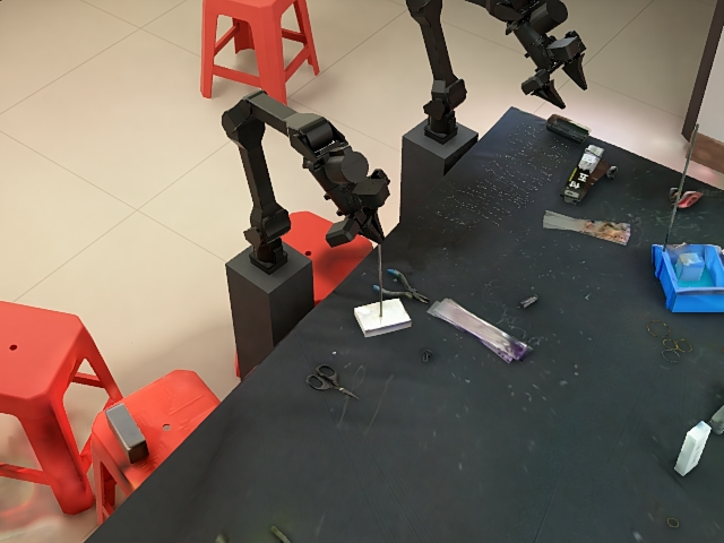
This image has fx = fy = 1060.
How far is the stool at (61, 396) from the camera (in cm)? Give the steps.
Physical span ≈ 52.6 cm
Opposite edges: (61, 312), (61, 510)
Apparent span = 510 − 312 = 198 px
Depth = focal length × physical span ÷ apparent span = 1060 × 52.6 ÷ 198 = 281.6 cm
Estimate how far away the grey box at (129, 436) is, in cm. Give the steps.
Physical span ≈ 14.0 cm
Opposite edges: (112, 407), (142, 458)
Apparent span = √((142 − 112)² + (458 − 407)²) = 59 px
Depth = focal length × physical span ÷ apparent span = 1060 × 14.0 ÷ 59 = 251.5 cm
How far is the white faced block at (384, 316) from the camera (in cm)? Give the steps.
Physical span ≈ 10.4 cm
Opposite edges: (358, 323), (405, 311)
Apparent span = √((405 − 358)² + (323 − 311)²) = 49 px
Depth = focal length × physical span ÷ apparent span = 1060 × 10.4 ÷ 49 = 225.0 cm
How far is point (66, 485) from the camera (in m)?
2.71
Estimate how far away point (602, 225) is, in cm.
248.3
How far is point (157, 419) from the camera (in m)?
2.46
